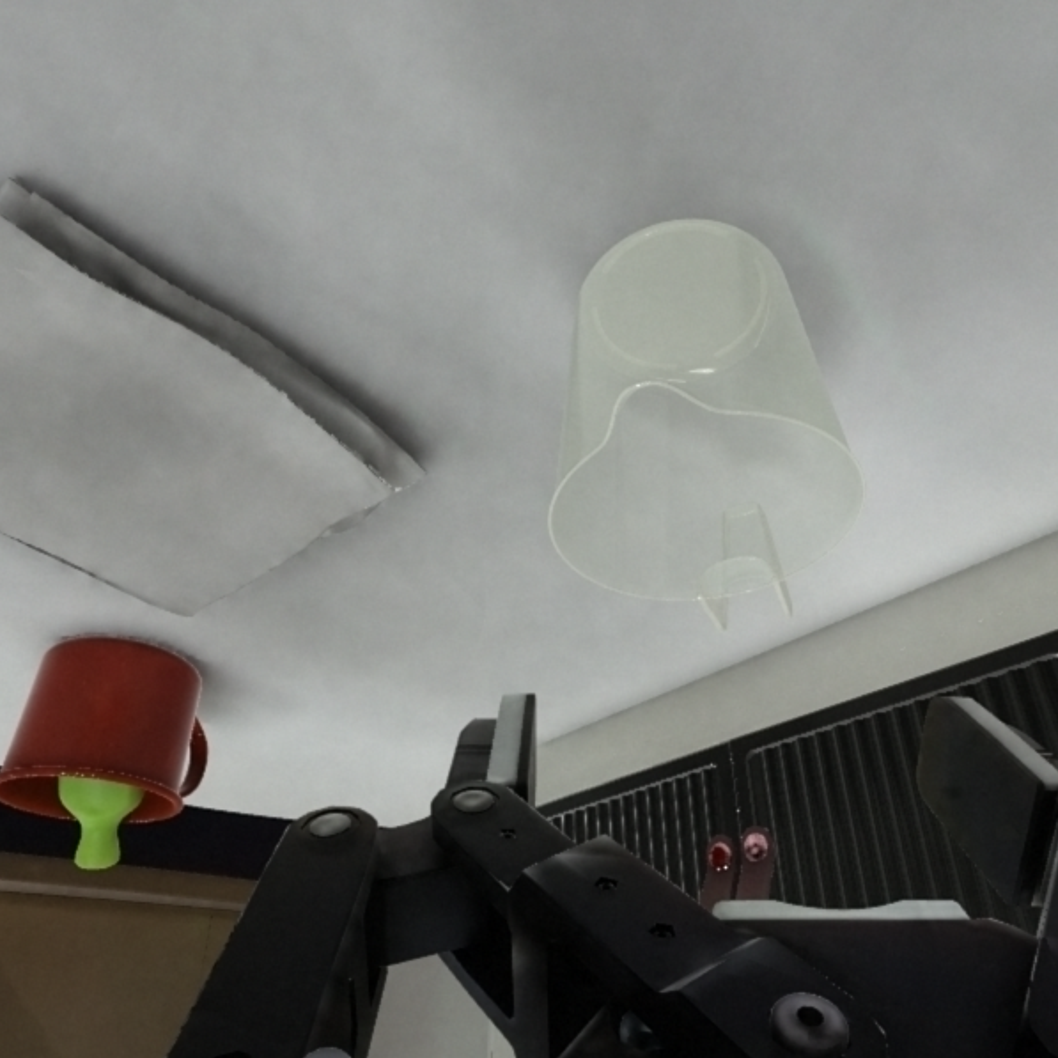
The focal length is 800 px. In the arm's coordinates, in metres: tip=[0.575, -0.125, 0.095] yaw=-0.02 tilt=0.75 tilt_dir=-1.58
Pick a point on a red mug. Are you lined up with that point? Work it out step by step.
Red mug: pixel (75, 709)
Where the gripper would land if lowered vertically: (668, 267)
Error right in the image ≈ -0.276 m
Error up in the image ≈ -0.233 m
Image right, in the arm's axes = (cos(yaw), sin(yaw)) = (cos(-0.02), sin(-0.02)) = (1.000, -0.020)
Image up, in the arm's axes = (-sin(yaw), cos(yaw)) = (0.020, 1.000)
Move = error right · image right + error up · image up = -0.276 · (1.000, -0.020) + (-0.233) · (0.020, 1.000) = (-0.281, -0.227) m
Target = tip + move = (0.575, -0.125) + (-0.281, -0.227) = (0.294, -0.352) m
Length of the move = √((-0.281)² + (-0.227)²) = 0.361 m
Lined up (within 0.02 m)? 0.361 ≥ 0.02, so no
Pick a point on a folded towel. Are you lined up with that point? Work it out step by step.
Folded towel: pixel (57, 447)
Where the gripper would land if lowered vertically: (668, 267)
Error right in the image ≈ -0.206 m
Error up in the image ≈ -0.064 m
Image right, in the arm's axes = (cos(yaw), sin(yaw)) = (cos(-0.02), sin(-0.02)) = (1.000, -0.020)
Image up, in the arm's axes = (-sin(yaw), cos(yaw)) = (0.020, 1.000)
Move = error right · image right + error up · image up = -0.206 · (1.000, -0.020) + (-0.064) · (0.020, 1.000) = (-0.207, -0.060) m
Target = tip + move = (0.575, -0.125) + (-0.207, -0.060) = (0.368, -0.185) m
Length of the move = √((-0.207)² + (-0.060)²) = 0.216 m
Lined up (within 0.02 m)? 0.216 ≥ 0.02, so no
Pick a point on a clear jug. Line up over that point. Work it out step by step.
Clear jug: pixel (670, 456)
Where the gripper would land if lowered vertically: (668, 267)
Error right in the image ≈ 0.005 m
Error up in the image ≈ -0.049 m
Image right, in the arm's axes = (cos(yaw), sin(yaw)) = (cos(-0.02), sin(-0.02)) = (1.000, -0.020)
Image up, in the arm's axes = (-sin(yaw), cos(yaw)) = (0.020, 1.000)
Move = error right · image right + error up · image up = 0.005 · (1.000, -0.020) + (-0.049) · (0.020, 1.000) = (0.004, -0.049) m
Target = tip + move = (0.575, -0.125) + (0.004, -0.049) = (0.579, -0.174) m
Length of the move = √(0.004² + (-0.049)²) = 0.049 m
Lined up already (within 0.02 m)? 0.049 ≥ 0.02, so no
